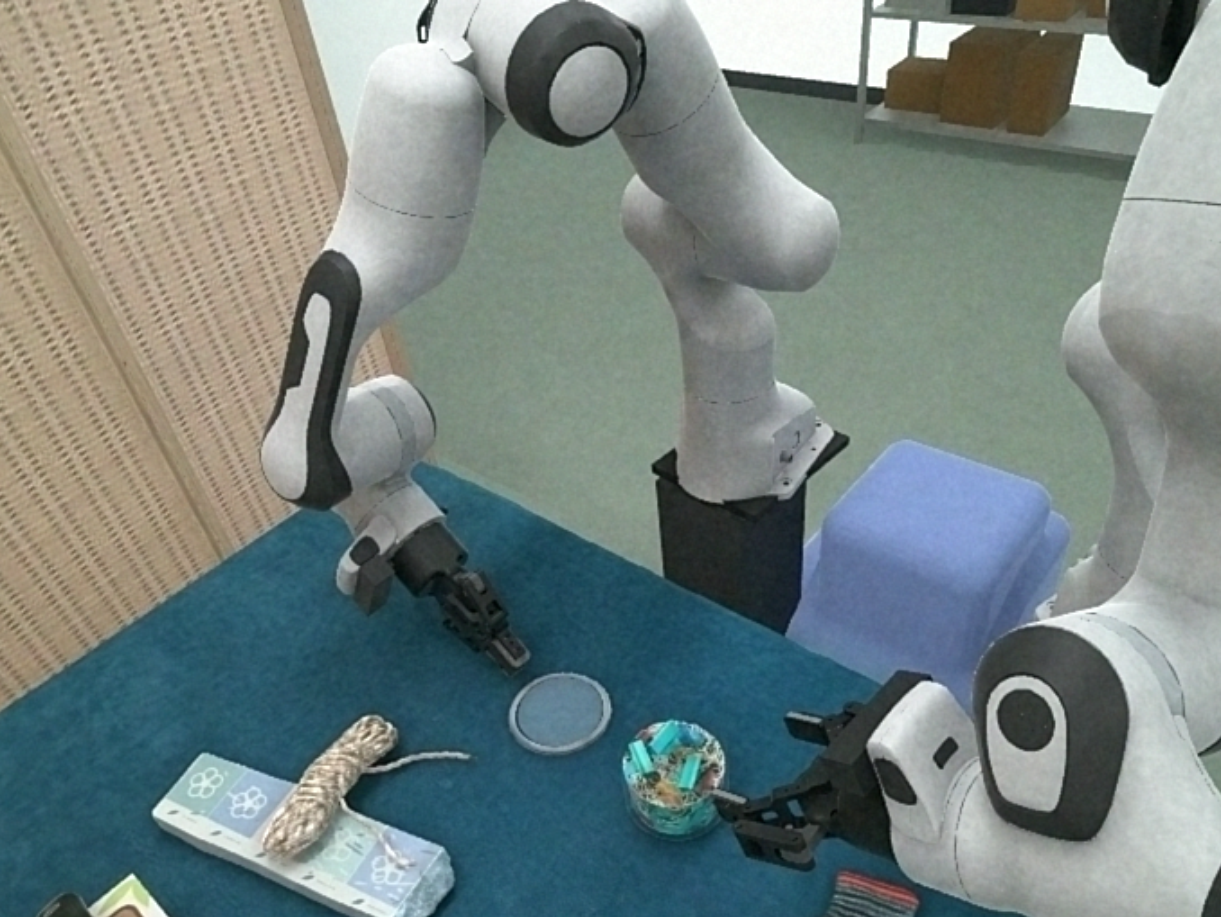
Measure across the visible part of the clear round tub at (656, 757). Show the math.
Real span ≈ 11.5 cm
Opposite edges: (666, 709), (685, 839)
Span in the image = √((685 - 666)² + (839 - 709)²) = 131 px
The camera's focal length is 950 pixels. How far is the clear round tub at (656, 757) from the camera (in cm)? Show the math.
Distance = focal length · real span / span in the image = 950 · 11.5 / 131 = 83.4 cm
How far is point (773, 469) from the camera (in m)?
1.178
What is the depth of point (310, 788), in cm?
86.8
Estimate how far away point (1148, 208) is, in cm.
43.3
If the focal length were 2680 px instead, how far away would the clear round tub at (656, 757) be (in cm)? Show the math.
Distance = focal length · real span / span in the image = 2680 · 11.5 / 131 = 235.3 cm
